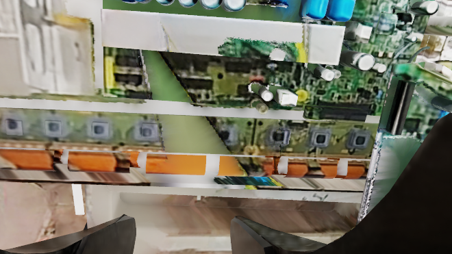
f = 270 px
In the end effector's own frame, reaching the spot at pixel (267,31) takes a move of 64 mm right, 57 mm up and 125 mm forward.
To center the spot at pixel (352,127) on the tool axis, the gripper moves 167 mm right and 42 mm down.
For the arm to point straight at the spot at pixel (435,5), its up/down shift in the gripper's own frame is 74 mm up.
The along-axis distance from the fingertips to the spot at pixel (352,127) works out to 148 mm.
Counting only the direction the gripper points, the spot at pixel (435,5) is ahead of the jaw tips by 154 mm.
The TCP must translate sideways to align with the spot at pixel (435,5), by 212 mm right.
